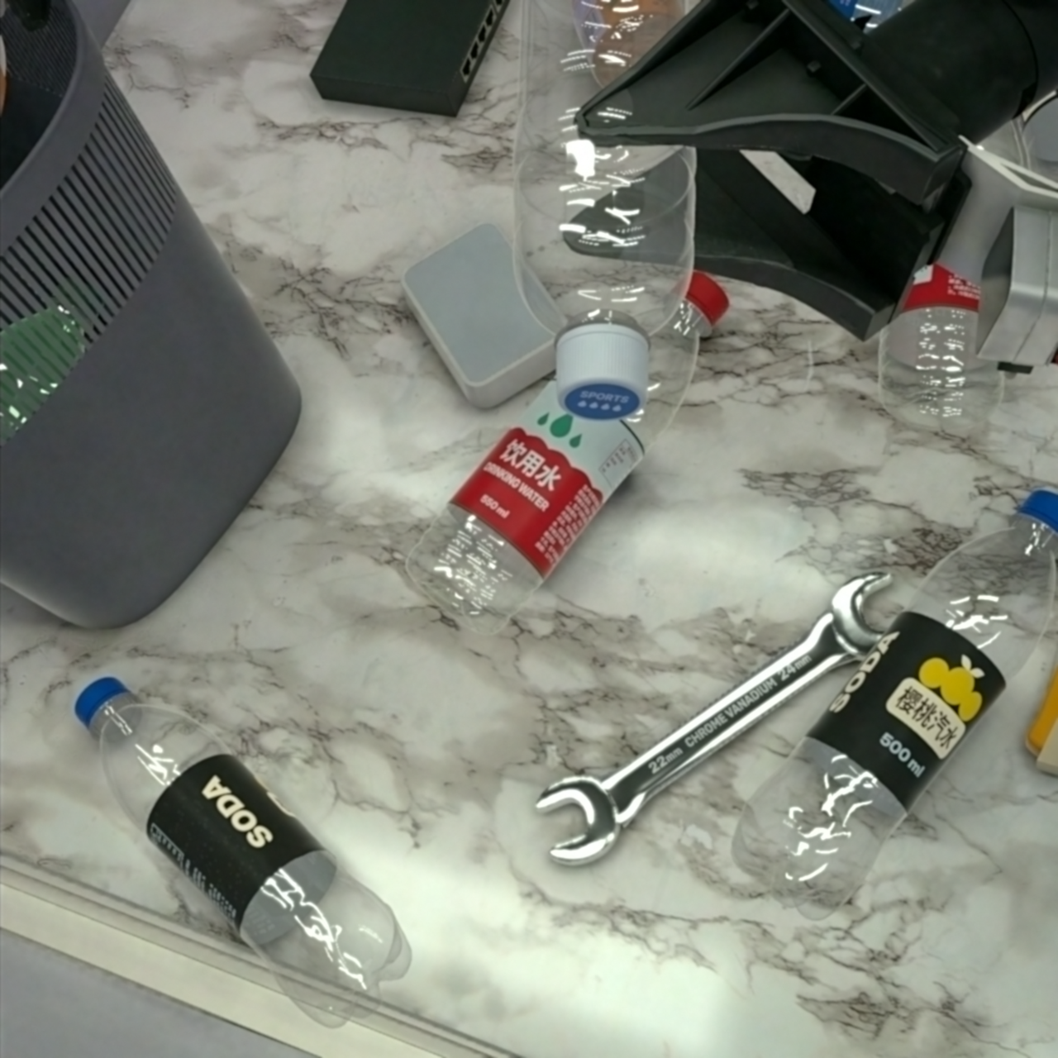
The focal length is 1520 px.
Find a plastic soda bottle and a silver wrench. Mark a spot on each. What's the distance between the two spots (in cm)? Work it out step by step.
Plastic soda bottle: pixel (241, 828), depth ≈ 74.8 cm
Silver wrench: pixel (741, 704), depth ≈ 76.5 cm
Difference in the image plane ≈ 25.5 cm
Depth difference = 76.5 - 74.8 = 1.7 cm
Straight-line distance = √(difference in the image plane² + depth difference²) = √(25.5² + 1.7²) = 25.6 cm
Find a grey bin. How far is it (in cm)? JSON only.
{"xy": [214, 374], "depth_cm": 81.4}
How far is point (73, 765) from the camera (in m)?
0.854
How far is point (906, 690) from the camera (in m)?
0.694
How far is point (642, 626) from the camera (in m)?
0.805
